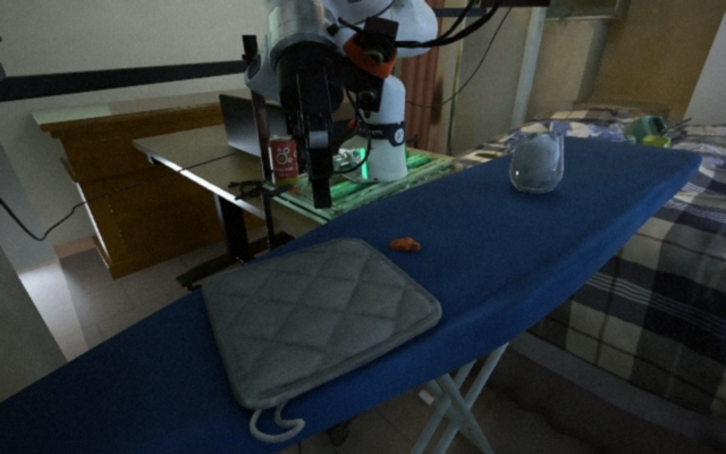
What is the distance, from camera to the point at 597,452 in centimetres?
111.3

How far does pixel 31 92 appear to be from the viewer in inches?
16.65

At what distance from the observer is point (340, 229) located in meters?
0.548

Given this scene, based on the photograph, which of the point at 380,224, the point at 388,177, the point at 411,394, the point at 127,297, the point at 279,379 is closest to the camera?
the point at 279,379

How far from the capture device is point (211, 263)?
179.9cm

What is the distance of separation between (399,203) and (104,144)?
1.757m

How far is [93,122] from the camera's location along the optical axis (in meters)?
1.639

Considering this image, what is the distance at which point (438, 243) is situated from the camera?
0.497 meters

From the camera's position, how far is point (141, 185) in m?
1.894

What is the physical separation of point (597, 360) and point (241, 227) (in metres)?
1.587

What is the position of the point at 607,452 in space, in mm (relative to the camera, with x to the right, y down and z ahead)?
(763, 703, 1100)

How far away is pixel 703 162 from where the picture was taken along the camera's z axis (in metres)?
1.225

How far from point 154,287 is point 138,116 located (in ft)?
2.913

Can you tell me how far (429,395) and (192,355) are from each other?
1.136m

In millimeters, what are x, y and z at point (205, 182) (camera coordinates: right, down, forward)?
(-463, -132, 1039)

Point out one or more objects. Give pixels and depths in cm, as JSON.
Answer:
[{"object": "red soda can", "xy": [286, 148], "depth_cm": 81.5}, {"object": "clear cup", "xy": [531, 154], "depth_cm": 62.5}]

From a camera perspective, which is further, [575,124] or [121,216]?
[121,216]

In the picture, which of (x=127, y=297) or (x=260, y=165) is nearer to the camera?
(x=260, y=165)
